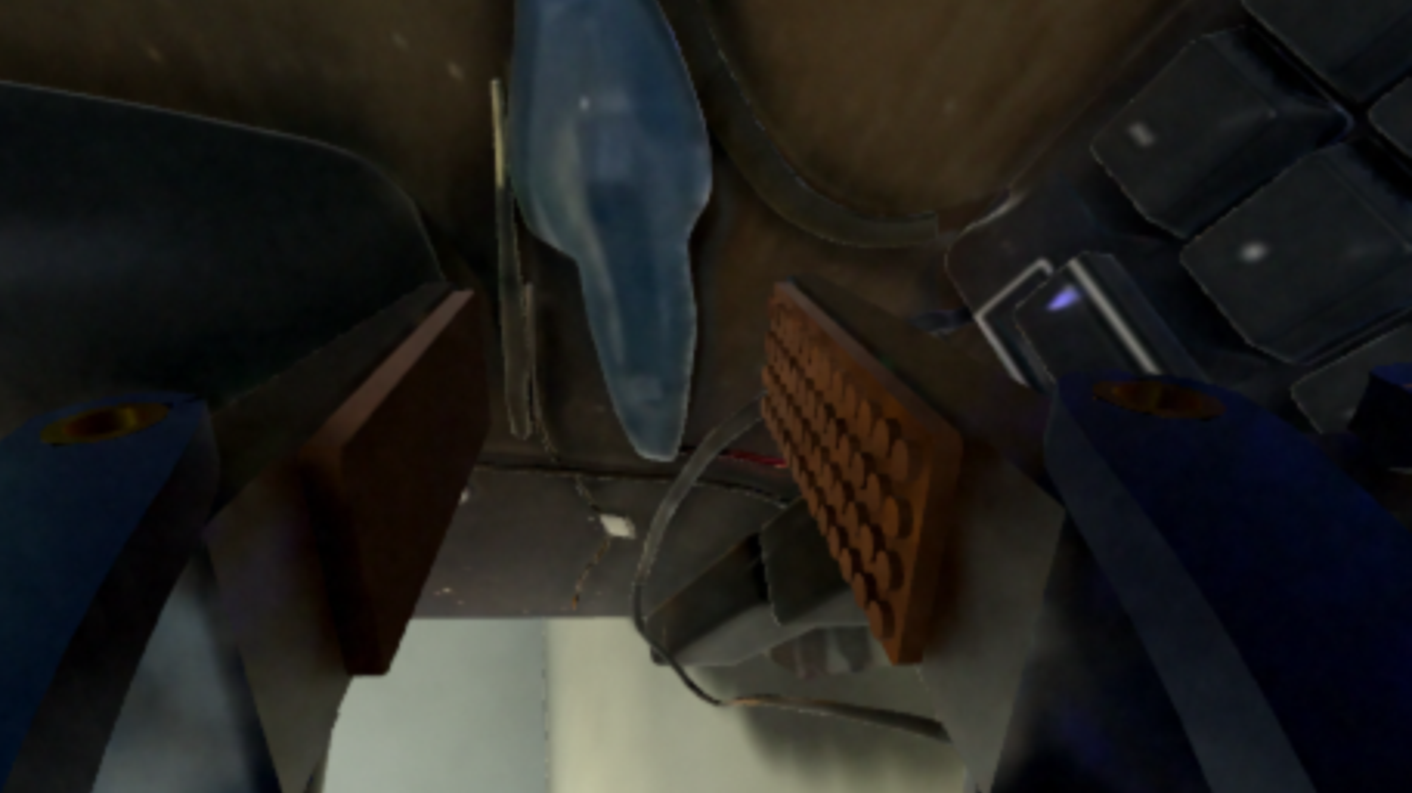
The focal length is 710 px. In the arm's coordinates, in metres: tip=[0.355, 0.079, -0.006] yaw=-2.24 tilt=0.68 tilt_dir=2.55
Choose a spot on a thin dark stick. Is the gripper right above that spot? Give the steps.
Thin dark stick: pixel (521, 422)
Spot straight below the gripper: (616, 269)
Offset right in the picture: about -0.022 m
Offset up in the picture: about -0.064 m
Picture right, in the arm's axes = (cos(yaw), sin(yaw)) = (cos(-2.24), sin(-2.24)) = (-0.620, -0.784)
Picture up, in the arm's axes = (-sin(yaw), cos(yaw)) = (0.784, -0.620)
Move = offset right * picture right + offset up * picture up = -0.022 * (-0.620, -0.784) + (-0.064) * (0.784, -0.620) = (-0.037, 0.057) m
Target = tip + move = (0.355, 0.079) + (-0.037, 0.057) = (0.318, 0.136) m
Distance to move = sqrt((-0.037)^2 + 0.057^2) = 0.068 m
Lined up (within 0.02 m)? 0.068 >= 0.02, so no
